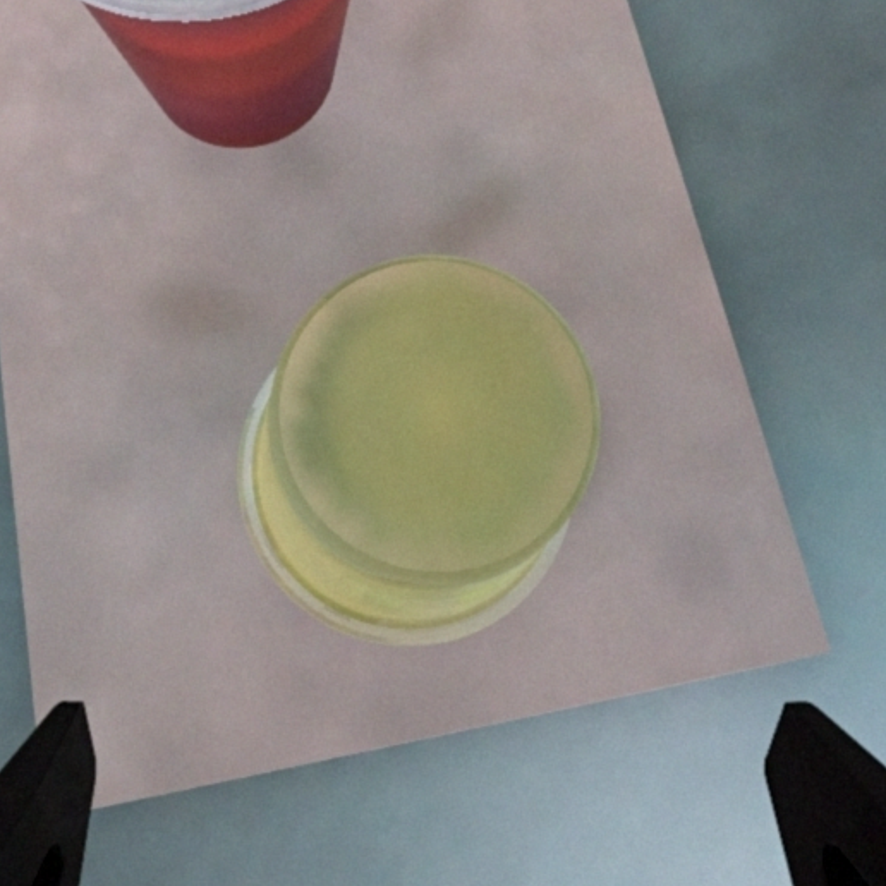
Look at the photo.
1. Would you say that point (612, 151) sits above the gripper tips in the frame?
Yes.
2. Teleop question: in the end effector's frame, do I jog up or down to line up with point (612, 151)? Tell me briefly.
The gripper should go up.
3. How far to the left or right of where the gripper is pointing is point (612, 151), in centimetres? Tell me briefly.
Close to 5.4 cm to the right.
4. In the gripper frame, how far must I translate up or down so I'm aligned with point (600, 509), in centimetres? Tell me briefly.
It's 3.7 cm down in the gripper's frame.
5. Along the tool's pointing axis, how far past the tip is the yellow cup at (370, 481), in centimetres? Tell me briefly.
2.4 cm from the fingertips.
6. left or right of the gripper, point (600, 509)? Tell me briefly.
That's right.
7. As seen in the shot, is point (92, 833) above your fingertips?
No.
